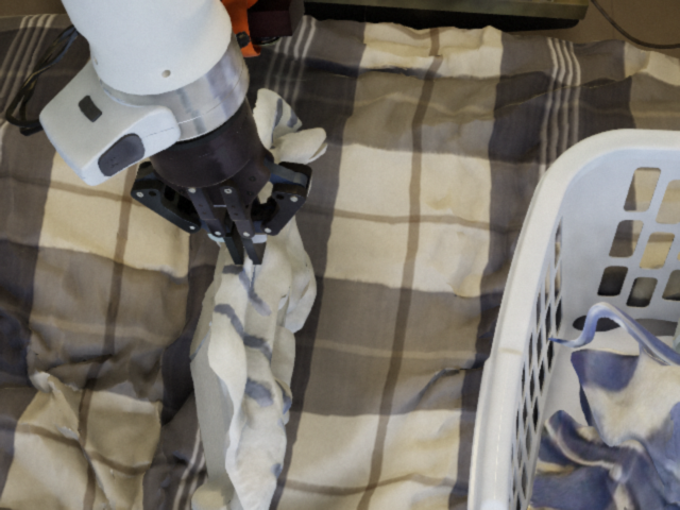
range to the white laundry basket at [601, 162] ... 1.15 metres
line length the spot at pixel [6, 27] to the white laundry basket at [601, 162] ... 0.74 metres
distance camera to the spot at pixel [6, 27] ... 1.53 metres
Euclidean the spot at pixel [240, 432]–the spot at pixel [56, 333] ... 0.35 metres
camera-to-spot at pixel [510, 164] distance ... 1.40 metres
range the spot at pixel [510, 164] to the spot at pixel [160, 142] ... 0.64 metres
